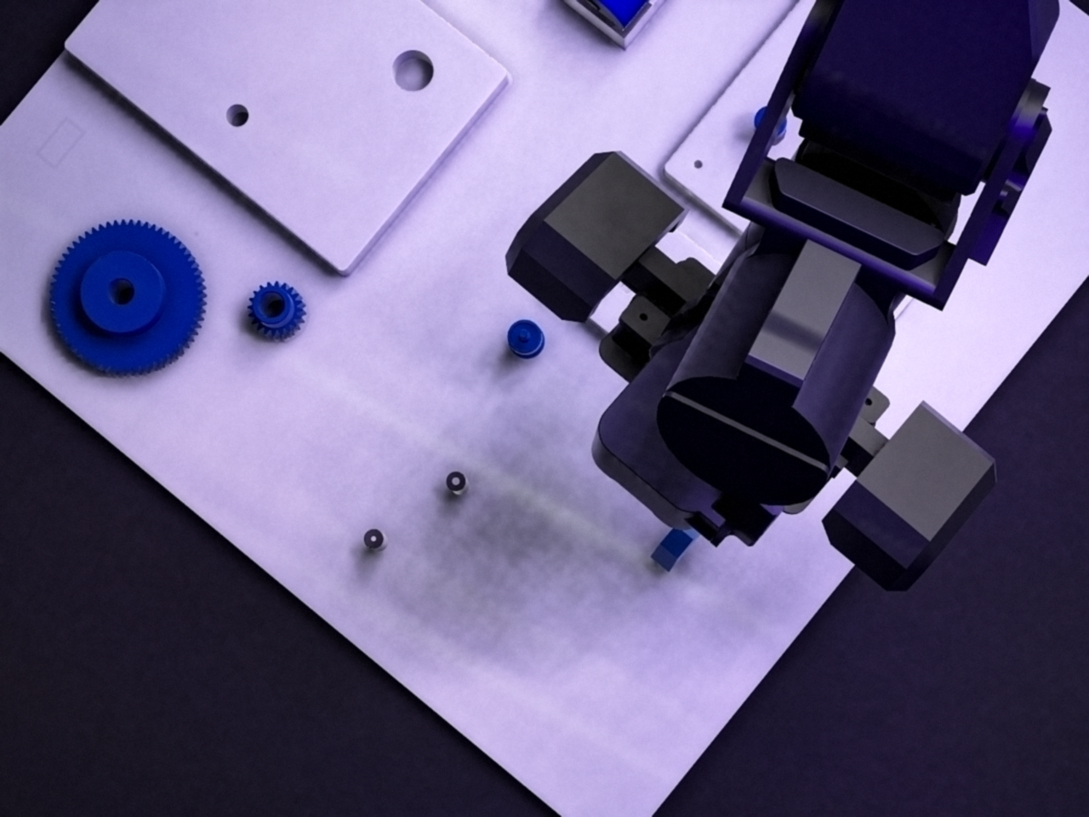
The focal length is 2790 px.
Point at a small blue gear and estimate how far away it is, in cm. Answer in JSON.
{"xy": [289, 322], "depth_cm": 112.0}
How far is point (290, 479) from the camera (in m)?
1.124
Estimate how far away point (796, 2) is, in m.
1.135
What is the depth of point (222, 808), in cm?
111.7
